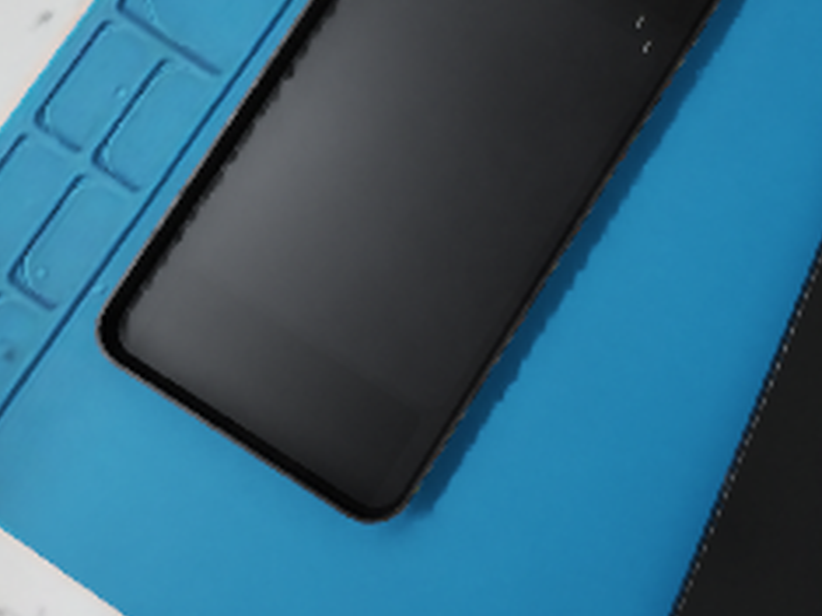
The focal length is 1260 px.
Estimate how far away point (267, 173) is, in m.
0.258
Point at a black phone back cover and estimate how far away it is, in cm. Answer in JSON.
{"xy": [466, 131], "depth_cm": 26.0}
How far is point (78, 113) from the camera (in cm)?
26.2
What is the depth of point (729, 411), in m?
0.253
